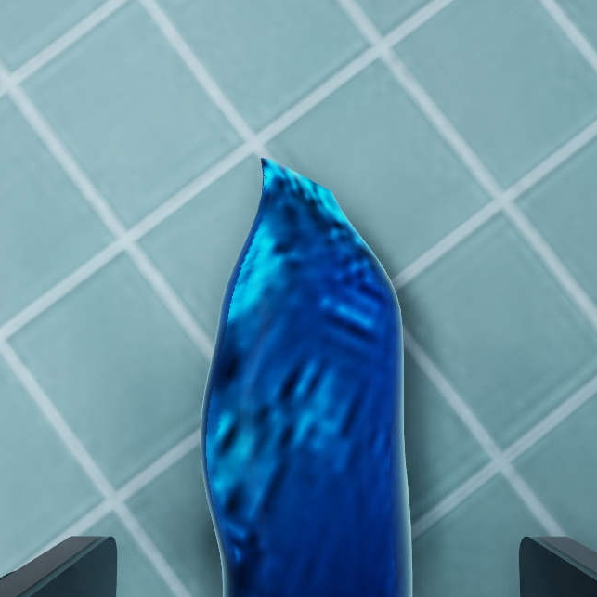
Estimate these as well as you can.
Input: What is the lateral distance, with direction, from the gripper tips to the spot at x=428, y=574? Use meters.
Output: Right: 0.026 metres.
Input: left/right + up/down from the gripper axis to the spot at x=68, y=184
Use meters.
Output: Left: 0.059 metres and up: 0.084 metres.
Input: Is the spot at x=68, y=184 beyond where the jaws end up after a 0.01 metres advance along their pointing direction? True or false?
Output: True.
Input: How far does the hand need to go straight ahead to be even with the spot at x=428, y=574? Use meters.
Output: 0.034 metres.
